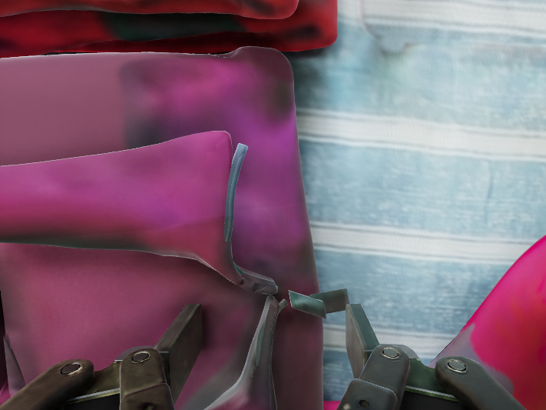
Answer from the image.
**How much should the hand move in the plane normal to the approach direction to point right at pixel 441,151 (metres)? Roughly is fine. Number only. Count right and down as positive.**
0.11, -0.08

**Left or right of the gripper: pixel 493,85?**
right

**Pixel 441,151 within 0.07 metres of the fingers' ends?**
No

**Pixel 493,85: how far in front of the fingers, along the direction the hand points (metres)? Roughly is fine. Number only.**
0.07

